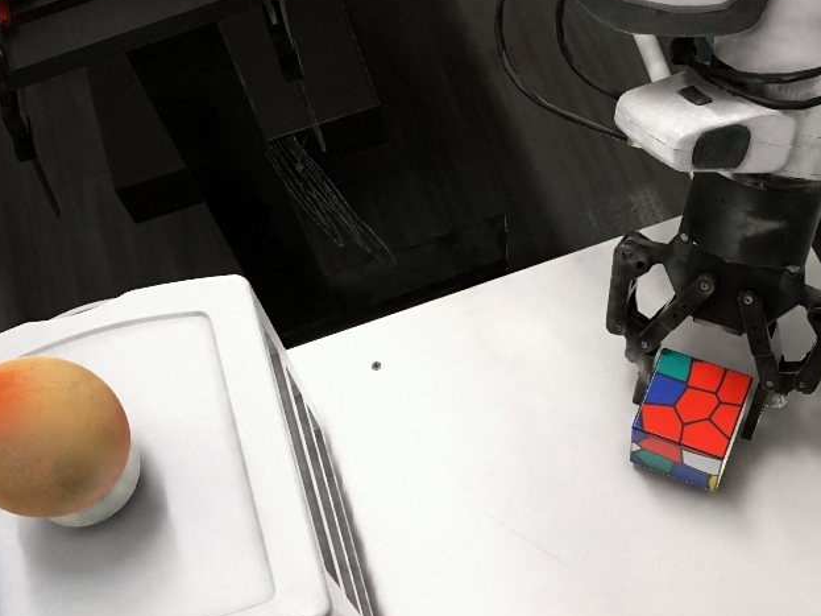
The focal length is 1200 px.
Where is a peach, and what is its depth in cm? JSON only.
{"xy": [54, 424], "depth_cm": 51.5}
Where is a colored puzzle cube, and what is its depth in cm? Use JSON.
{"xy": [670, 438], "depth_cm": 70.9}
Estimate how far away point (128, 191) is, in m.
1.68
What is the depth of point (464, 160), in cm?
189.3
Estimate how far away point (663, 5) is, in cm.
58.5
